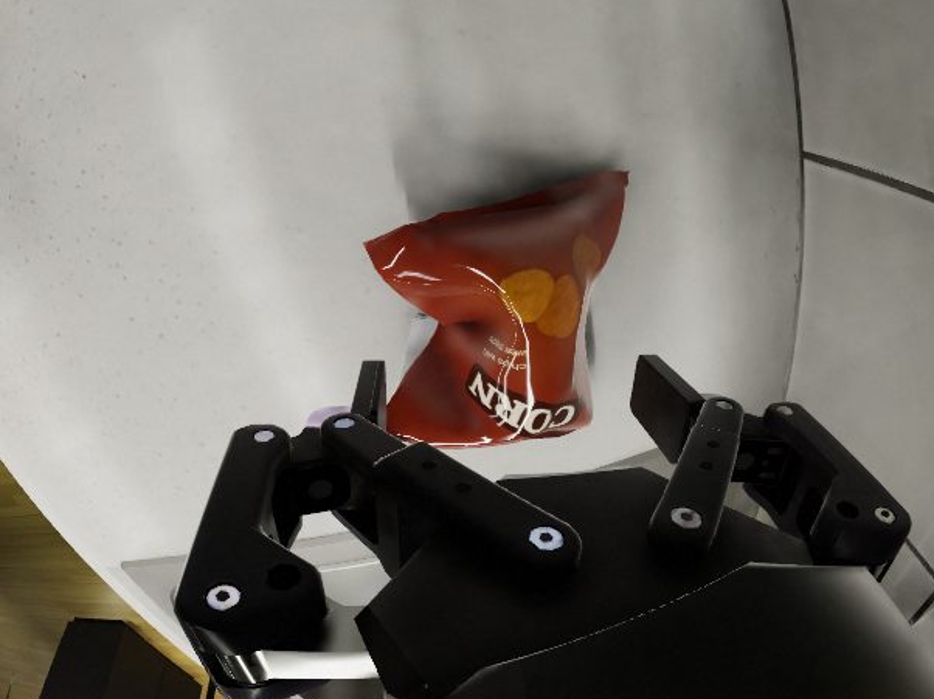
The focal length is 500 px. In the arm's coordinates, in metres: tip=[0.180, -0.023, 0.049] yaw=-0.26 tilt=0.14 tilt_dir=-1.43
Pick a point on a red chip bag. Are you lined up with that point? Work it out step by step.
Red chip bag: at (487, 321)
Where the gripper would land: (482, 309)
Gap right in the image ≈ 0.003 m
Gap up in the image ≈ -0.008 m
Image right, in the arm's axes = (cos(yaw), sin(yaw)) = (cos(-0.26), sin(-0.26)) = (0.966, -0.257)
Image up, in the arm's axes = (-sin(yaw), cos(yaw)) = (0.257, 0.966)
Move = gap right * image right + gap up * image up = 0.003 * (0.966, -0.257) + (-0.008) * (0.257, 0.966) = (0.001, -0.008) m
Target = tip + move = (0.180, -0.023) + (0.001, -0.008) = (0.181, -0.031) m
Length of the move = sqrt(0.001^2 + (-0.008)^2) = 0.008 m
Lined up (within 0.02 m)? 0.008 < 0.02, so yes
